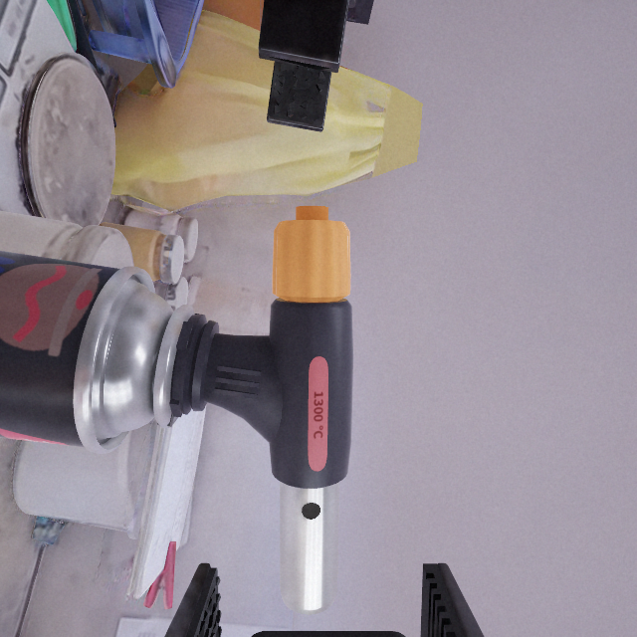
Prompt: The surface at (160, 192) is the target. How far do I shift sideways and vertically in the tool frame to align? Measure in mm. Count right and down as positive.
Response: (-171, -170)

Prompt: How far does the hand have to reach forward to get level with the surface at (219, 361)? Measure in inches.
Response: 1.1

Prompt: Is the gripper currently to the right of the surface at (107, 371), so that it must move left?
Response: Yes.

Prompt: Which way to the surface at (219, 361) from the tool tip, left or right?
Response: left

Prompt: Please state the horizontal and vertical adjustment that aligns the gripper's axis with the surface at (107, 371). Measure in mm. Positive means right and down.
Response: (-64, -67)

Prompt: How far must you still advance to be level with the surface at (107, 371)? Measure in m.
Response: 0.010

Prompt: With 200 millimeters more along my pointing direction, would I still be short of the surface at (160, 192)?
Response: Yes.

